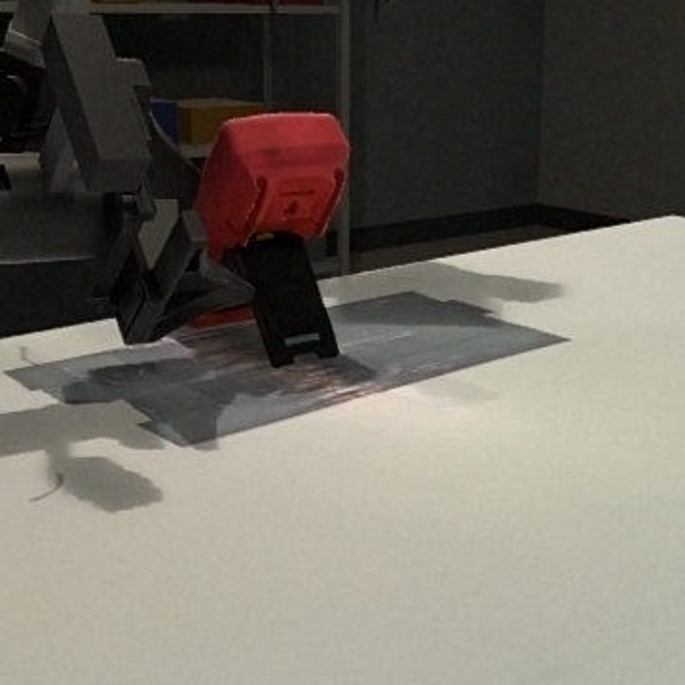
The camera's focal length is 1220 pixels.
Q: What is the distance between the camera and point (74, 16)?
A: Around 60 cm.
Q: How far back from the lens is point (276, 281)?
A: Around 75 cm.
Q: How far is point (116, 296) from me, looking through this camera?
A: Around 69 cm.
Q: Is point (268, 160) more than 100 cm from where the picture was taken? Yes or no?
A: No.
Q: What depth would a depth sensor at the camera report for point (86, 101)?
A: Around 57 cm.
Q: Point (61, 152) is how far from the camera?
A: Around 60 cm.
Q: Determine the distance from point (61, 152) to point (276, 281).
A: Around 19 cm.
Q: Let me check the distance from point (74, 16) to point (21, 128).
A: Around 65 cm.
